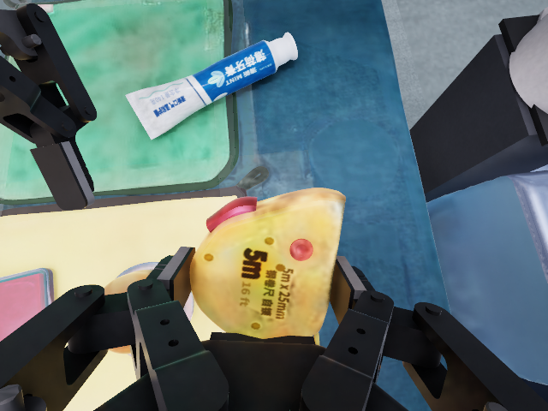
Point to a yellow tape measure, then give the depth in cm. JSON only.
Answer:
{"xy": [283, 291], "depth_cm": 13.6}

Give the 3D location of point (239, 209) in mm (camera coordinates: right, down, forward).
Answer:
(-16, 2, 131)

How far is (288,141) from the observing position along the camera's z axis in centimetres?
33.2

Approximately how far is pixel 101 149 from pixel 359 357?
358 millimetres

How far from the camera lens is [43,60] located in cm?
15.2

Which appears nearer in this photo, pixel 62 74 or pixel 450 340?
pixel 450 340

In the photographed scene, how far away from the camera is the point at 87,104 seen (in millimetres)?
169

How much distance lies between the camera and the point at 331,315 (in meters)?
0.286

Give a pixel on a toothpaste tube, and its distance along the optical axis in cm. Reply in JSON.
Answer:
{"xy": [226, 76], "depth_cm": 31.3}

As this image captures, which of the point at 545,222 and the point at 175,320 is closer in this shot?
the point at 175,320

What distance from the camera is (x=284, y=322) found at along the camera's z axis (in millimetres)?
140

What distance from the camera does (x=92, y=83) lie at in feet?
1.158

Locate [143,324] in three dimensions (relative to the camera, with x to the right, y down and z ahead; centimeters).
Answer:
(-3.5, 3.2, 7.6)

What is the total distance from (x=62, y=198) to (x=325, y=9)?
37.9 cm

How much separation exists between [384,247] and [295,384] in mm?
257

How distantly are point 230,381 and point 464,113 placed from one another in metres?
0.502

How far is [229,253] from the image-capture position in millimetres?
130

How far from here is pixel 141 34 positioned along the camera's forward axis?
368 mm

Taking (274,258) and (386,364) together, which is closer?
(274,258)
